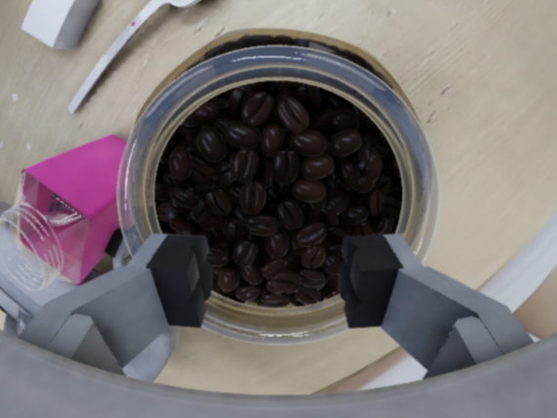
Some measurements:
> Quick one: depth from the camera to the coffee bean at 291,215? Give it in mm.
85 millimetres
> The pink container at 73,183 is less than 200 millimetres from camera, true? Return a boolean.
true
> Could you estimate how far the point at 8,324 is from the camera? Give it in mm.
134 millimetres
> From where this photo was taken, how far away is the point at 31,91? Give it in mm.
177 millimetres
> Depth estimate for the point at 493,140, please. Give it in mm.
195 millimetres
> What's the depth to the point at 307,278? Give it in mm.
95 millimetres
